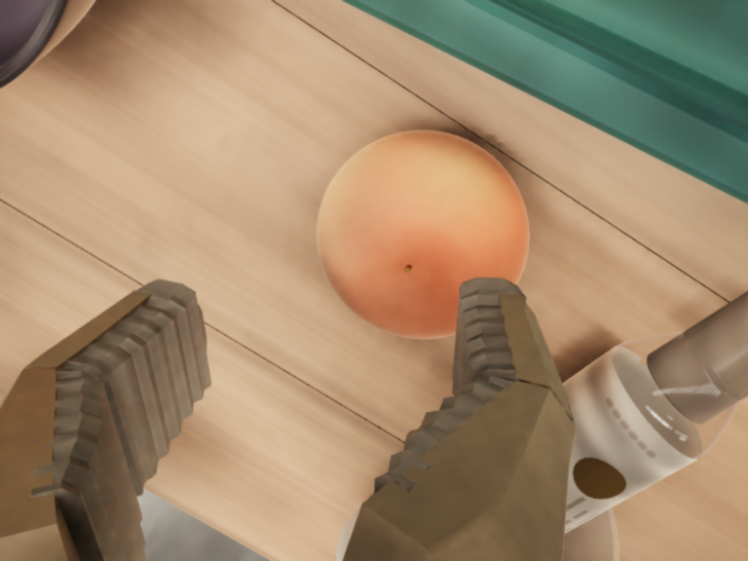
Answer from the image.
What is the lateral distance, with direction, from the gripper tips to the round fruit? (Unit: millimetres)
right 23 mm
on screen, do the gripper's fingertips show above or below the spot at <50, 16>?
below
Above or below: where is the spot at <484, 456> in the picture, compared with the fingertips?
below
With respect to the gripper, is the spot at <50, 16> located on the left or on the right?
left
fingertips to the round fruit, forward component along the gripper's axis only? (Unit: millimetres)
24 mm
